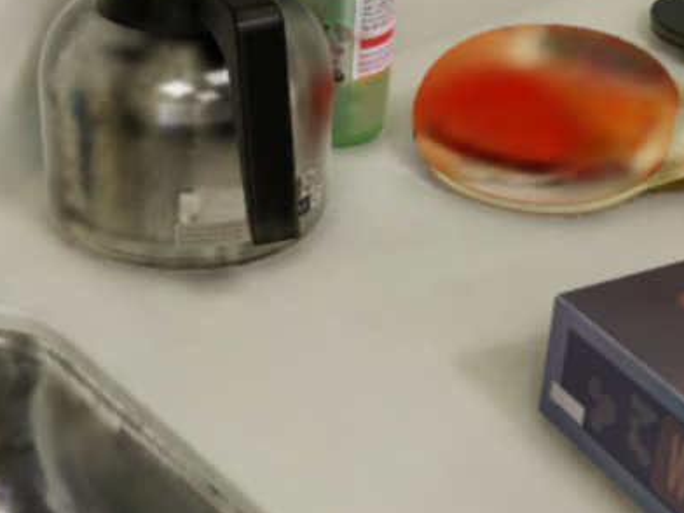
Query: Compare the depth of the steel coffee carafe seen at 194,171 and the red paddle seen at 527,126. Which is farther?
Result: red paddle
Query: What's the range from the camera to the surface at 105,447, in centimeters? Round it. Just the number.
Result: 73
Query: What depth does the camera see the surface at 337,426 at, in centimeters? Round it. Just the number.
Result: 69
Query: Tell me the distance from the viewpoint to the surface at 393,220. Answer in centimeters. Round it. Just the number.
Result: 85
